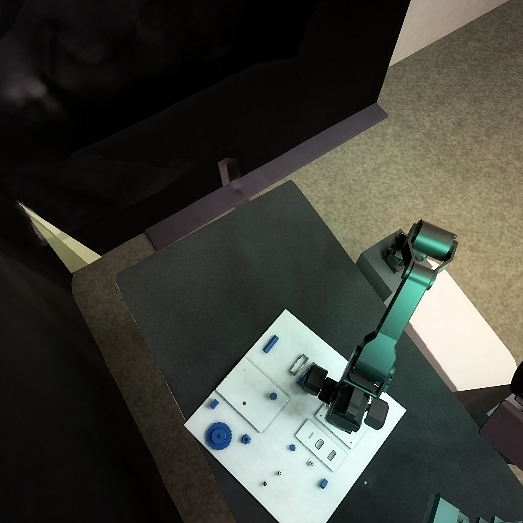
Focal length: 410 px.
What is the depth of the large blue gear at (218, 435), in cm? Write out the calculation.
Actual size ≈ 6.2 cm
Edges: (211, 447), (226, 424)
Size in the image = √((226 − 211)² + (447 − 424)²) = 27 px
Distance from the camera = focal length × actual size / size in the image = 410 × 6.2 / 27 = 94.1 cm
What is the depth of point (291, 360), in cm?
103.7
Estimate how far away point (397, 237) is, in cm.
100.8
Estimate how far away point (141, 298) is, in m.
1.110
